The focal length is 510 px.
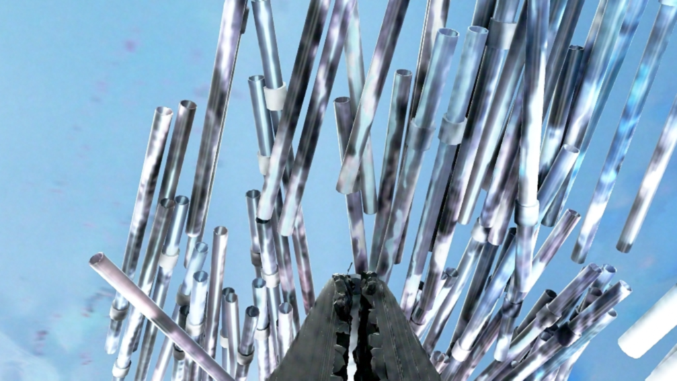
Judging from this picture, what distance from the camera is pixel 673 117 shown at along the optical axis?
0.307ft

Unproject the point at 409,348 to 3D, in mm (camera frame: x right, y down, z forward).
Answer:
(10, 23, 73)

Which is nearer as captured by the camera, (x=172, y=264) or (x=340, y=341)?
(x=340, y=341)

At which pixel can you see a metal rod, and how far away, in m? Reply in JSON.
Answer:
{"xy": [670, 138], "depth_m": 0.096}

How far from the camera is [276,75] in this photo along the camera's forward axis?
8.8 cm

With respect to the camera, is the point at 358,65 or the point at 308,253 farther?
the point at 308,253

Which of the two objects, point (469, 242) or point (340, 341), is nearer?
point (340, 341)

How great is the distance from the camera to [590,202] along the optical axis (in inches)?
4.20

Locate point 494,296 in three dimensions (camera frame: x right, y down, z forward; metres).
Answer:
(0.034, 0.023, 0.112)

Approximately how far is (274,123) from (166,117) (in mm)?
20

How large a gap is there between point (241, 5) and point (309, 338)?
0.052 m

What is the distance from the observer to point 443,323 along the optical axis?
0.408 ft

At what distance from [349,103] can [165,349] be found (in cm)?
8.2

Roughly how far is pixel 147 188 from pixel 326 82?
4.5 centimetres

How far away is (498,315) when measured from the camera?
0.121 meters

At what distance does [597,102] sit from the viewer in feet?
0.299

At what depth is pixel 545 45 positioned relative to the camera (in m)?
0.077

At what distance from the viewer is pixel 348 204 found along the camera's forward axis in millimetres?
103
